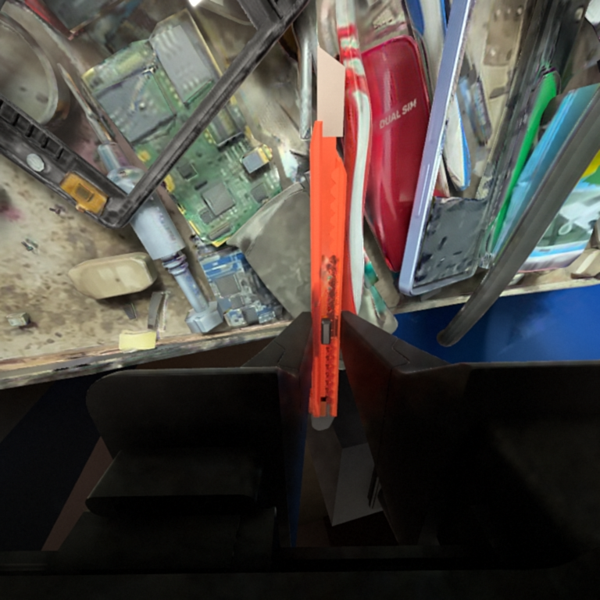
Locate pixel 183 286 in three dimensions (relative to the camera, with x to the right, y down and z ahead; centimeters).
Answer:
(-5.9, -0.7, 12.6)

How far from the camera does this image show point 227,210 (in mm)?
124

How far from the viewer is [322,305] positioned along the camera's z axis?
0.338 ft

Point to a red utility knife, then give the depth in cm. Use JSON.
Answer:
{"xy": [326, 226], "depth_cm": 9.0}

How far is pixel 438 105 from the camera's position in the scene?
0.339 feet

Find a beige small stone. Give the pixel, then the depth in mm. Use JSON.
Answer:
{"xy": [143, 270], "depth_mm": 120}

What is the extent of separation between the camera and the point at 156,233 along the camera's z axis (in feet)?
0.364

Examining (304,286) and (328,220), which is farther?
(304,286)

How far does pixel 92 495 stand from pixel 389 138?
0.144 metres

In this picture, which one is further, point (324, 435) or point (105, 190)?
point (324, 435)

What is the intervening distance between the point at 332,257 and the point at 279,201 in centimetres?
4.2

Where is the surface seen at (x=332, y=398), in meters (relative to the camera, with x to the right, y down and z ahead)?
(0.016, 0.047, 0.120)

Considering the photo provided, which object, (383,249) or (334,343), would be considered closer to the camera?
(334,343)

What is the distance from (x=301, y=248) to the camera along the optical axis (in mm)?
120

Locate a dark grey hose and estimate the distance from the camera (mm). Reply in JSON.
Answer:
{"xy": [568, 159], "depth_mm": 109}

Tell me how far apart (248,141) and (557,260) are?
193 mm

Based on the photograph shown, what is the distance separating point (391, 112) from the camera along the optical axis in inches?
4.26

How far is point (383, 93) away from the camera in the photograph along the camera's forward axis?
10.4cm

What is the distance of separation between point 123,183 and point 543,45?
20.7 cm

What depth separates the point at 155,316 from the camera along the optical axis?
0.140 metres
